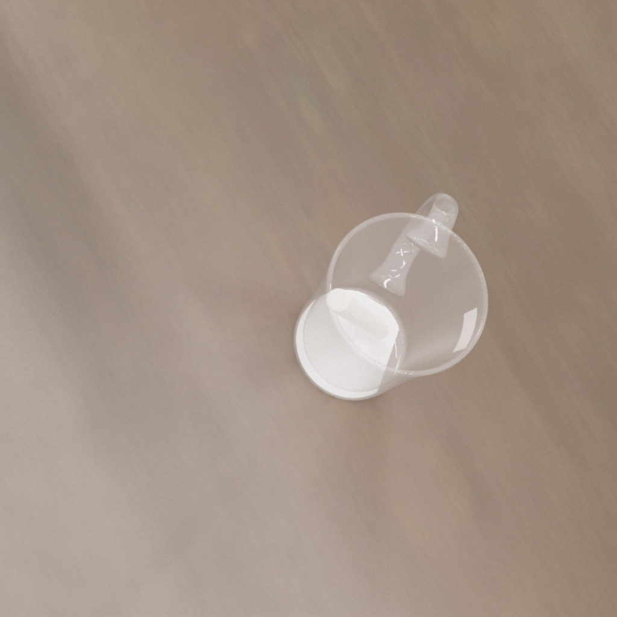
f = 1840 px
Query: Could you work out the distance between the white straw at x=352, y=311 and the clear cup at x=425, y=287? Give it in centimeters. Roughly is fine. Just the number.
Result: 10
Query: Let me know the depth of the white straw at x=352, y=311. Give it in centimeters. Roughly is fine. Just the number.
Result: 88
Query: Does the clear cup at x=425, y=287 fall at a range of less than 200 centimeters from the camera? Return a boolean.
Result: true
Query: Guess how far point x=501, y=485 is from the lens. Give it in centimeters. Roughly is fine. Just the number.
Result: 100
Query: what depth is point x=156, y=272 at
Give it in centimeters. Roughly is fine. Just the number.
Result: 98
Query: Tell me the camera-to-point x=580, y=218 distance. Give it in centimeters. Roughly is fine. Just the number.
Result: 106
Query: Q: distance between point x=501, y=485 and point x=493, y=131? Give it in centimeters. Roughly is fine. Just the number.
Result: 21
